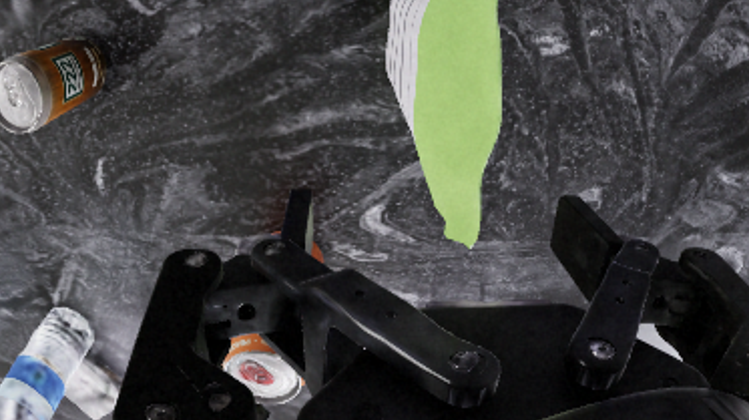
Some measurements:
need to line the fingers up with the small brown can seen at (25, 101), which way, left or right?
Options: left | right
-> left
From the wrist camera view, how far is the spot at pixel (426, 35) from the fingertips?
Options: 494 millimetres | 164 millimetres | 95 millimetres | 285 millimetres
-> 95 millimetres
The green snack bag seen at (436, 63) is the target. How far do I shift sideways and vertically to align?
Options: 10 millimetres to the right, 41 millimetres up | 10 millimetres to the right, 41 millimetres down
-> 10 millimetres to the right, 41 millimetres up
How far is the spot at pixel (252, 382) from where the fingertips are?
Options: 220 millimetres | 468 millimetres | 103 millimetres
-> 220 millimetres
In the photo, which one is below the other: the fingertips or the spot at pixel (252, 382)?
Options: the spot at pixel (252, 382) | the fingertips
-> the spot at pixel (252, 382)
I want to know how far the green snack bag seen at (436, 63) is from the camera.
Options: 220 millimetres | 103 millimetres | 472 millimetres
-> 220 millimetres
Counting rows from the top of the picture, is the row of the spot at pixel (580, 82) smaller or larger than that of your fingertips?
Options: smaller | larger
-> smaller
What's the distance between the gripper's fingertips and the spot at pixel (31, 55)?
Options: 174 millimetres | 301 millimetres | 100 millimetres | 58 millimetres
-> 301 millimetres
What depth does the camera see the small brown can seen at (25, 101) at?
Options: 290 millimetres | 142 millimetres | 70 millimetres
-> 290 millimetres
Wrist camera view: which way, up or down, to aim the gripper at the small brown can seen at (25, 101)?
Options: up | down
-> up
